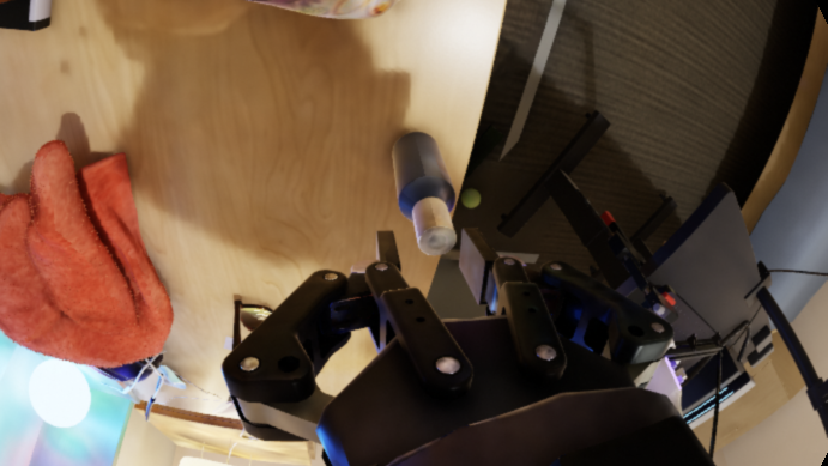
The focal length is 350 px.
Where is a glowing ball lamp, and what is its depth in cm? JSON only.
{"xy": [60, 409], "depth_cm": 42.1}
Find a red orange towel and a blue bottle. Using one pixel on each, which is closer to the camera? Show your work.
Red orange towel: pixel (82, 304), depth ≈ 24.6 cm
Blue bottle: pixel (418, 181), depth ≈ 19.8 cm
Comparison: 19.8 < 24.6
Answer: blue bottle
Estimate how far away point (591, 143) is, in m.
0.925
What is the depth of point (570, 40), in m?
0.802
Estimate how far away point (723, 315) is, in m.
0.398
